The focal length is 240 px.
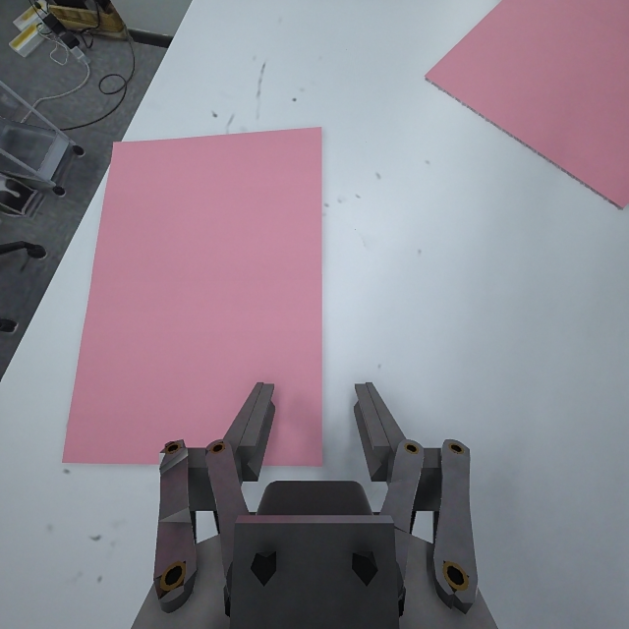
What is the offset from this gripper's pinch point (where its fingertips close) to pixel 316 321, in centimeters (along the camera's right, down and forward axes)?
(0.2, -5.1, 2.6)

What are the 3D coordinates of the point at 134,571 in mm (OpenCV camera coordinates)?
(-134, 192, 179)

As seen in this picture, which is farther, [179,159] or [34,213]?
[34,213]

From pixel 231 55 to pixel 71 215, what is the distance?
4.701 feet

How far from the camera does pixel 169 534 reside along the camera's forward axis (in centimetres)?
7.3

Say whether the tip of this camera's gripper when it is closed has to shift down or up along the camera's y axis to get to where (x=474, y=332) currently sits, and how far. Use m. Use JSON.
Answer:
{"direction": "up", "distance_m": 0.042}

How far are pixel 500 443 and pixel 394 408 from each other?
7.9 centimetres

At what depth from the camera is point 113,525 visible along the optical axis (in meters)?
0.18

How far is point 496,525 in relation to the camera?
0.17 meters

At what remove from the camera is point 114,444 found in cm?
19.2

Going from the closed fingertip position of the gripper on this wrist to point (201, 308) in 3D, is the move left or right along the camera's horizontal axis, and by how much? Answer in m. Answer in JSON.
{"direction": "left", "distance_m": 0.097}

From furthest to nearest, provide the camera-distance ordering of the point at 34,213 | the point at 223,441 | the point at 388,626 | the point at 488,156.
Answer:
the point at 34,213 → the point at 488,156 → the point at 223,441 → the point at 388,626

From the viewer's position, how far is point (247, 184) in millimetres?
224

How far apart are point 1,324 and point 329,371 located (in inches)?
62.07

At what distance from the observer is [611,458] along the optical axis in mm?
171

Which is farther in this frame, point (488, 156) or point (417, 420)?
point (488, 156)

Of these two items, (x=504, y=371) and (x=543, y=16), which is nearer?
(x=504, y=371)

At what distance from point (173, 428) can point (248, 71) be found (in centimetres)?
35.0

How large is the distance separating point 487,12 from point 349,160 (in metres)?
0.21

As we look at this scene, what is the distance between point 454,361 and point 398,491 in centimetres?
13.4

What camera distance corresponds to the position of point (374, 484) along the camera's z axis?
178mm

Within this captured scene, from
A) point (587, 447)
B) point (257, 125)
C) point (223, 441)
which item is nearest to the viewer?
point (223, 441)

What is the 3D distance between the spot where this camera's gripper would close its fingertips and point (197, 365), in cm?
10.2

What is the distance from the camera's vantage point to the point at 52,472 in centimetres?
19.4

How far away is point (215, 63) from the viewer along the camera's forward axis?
25.3cm

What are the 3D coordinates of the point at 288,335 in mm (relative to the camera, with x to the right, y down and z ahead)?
(-21, 17, 198)

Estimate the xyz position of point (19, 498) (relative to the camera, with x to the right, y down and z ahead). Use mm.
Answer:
(-237, 148, 192)
